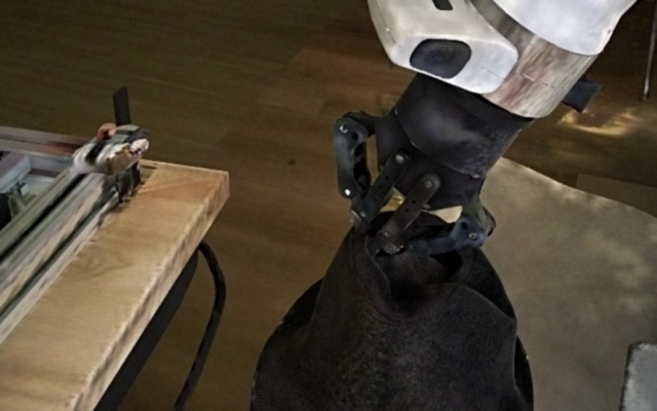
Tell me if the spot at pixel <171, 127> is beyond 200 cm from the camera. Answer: Yep.
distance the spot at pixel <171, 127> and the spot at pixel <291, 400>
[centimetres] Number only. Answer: 203.2
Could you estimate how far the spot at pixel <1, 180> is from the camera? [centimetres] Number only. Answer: 60.2
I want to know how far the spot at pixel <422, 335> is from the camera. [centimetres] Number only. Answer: 46.7
